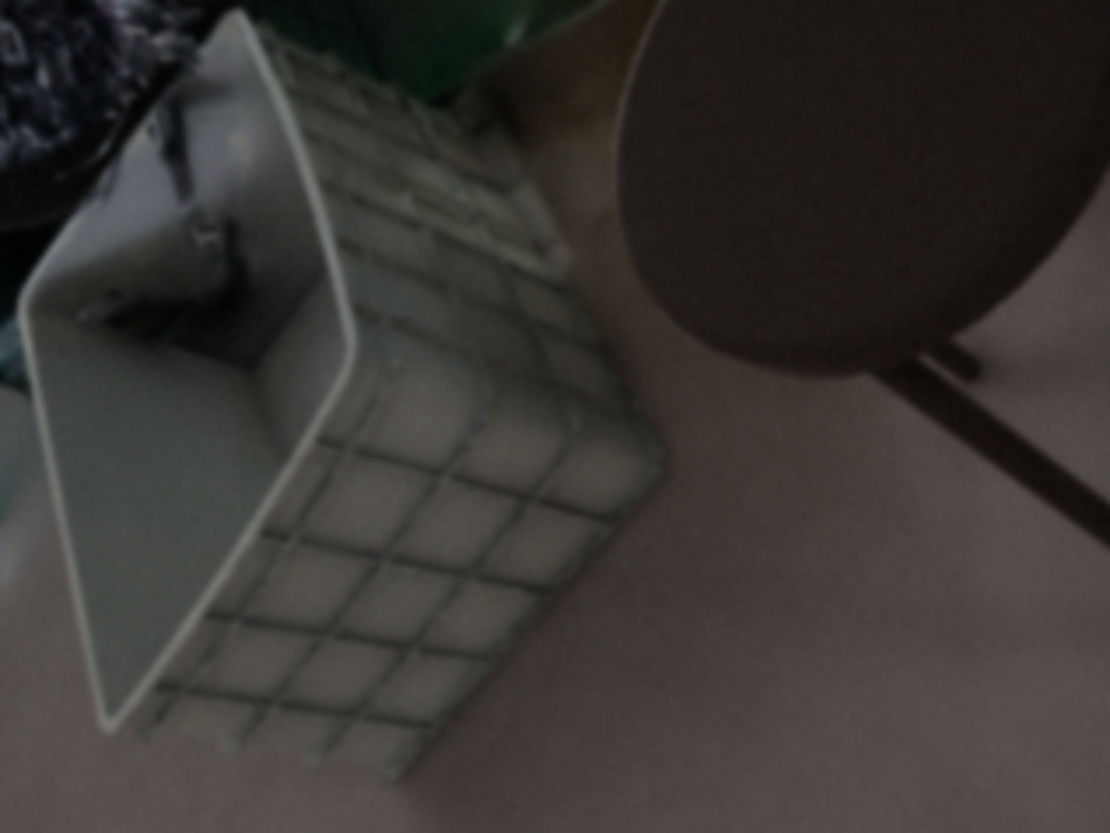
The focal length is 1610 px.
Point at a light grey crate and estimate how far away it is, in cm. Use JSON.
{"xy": [372, 344], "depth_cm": 122.9}
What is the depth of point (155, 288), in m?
1.803
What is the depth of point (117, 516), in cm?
156.2
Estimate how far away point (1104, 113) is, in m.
0.682
